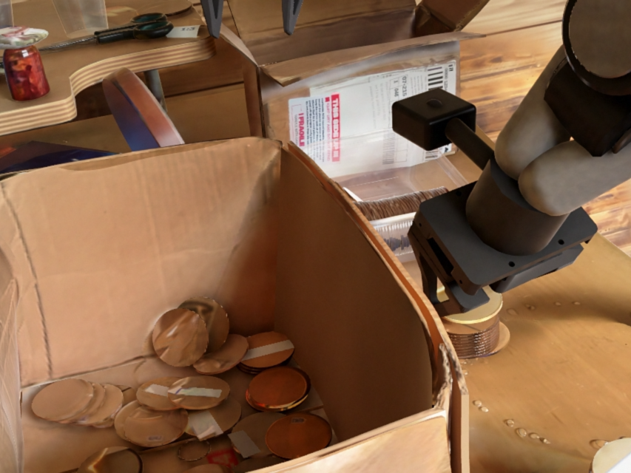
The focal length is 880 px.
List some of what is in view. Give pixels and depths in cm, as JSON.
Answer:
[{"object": "tan disc", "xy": [100, 395], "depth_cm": 71.7}, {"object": "brown disc", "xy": [208, 314], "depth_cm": 75.3}, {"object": "round disc", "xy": [267, 351], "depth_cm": 74.5}, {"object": "curved reddish-brown blue band", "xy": [137, 110], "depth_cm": 74.8}]

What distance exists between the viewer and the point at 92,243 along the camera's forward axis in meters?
0.723

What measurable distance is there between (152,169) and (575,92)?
0.363m

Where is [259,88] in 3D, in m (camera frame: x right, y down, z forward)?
(-0.053, -0.140, 0.835)

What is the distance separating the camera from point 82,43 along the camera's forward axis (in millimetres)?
860

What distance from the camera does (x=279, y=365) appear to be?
28.71 inches

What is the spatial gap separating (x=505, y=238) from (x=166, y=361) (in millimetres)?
347

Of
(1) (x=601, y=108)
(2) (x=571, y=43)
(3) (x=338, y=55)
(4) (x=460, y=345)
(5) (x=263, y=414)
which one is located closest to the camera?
(2) (x=571, y=43)

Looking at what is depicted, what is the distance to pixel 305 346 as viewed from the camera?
719 mm

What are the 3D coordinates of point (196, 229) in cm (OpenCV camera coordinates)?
(-10.0, -0.6, 73.9)

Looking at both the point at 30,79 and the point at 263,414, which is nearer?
the point at 263,414

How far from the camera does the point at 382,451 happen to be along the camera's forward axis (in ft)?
1.284

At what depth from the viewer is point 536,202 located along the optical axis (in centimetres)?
49.5

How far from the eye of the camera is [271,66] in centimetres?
81.6

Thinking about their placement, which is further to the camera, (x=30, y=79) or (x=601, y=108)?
(x=30, y=79)

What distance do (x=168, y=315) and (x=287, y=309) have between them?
0.337 ft

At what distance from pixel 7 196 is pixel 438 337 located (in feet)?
1.271

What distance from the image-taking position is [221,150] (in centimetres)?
71.6
